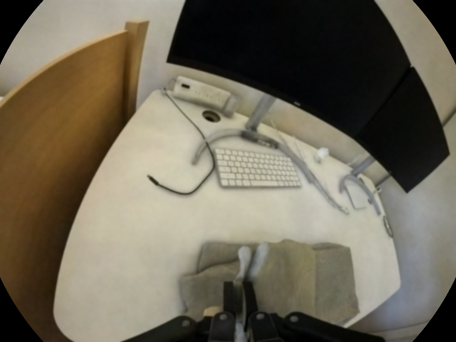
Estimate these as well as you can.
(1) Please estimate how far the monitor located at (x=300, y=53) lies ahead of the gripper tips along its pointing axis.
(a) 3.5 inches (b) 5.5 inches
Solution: b
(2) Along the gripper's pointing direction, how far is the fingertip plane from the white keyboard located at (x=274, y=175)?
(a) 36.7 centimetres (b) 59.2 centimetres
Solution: a
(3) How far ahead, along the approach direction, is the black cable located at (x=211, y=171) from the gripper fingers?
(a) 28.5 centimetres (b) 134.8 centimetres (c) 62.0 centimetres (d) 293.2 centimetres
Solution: a
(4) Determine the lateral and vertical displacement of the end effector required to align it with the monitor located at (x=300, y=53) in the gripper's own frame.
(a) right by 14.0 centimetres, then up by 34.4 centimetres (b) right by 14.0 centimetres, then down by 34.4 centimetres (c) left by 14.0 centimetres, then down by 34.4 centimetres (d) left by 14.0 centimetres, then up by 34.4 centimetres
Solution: a
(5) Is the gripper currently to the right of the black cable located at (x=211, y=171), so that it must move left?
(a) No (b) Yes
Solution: b
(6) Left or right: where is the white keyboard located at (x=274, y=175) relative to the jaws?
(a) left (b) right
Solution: b
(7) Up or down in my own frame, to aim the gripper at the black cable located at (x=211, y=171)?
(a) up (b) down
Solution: a
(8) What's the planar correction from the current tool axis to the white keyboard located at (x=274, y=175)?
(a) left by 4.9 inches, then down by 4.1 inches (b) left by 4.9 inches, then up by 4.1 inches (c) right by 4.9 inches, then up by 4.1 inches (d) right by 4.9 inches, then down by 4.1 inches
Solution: c
